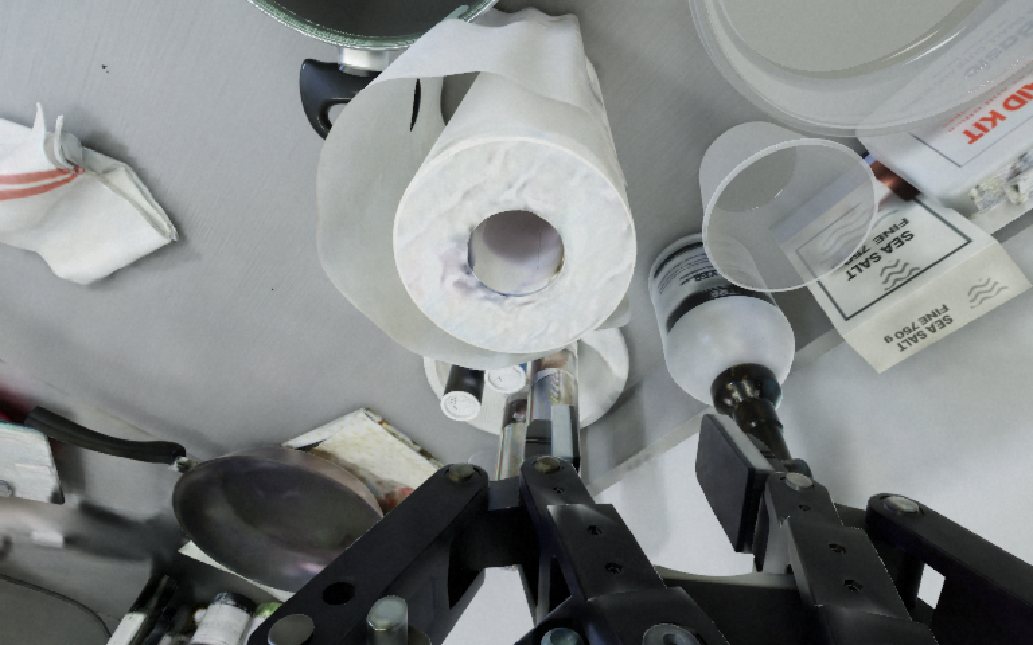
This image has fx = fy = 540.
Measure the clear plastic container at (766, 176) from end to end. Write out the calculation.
Actual size ≈ 11.9 cm
Edges: (758, 291), (804, 135)
Apparent size = √((804 - 758)² + (291 - 135)²) = 163 px
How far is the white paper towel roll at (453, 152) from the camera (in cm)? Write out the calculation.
Actual size ≈ 16.1 cm
Edges: (421, 36), (513, 365)
Apparent size = √((513 - 421)² + (365 - 36)²) = 342 px
Distance from the camera = focal length × actual size / apparent size = 540 × 16.1 / 342 = 25.4 cm
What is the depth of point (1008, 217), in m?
0.362
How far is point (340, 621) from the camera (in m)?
0.074
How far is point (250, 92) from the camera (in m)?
0.475
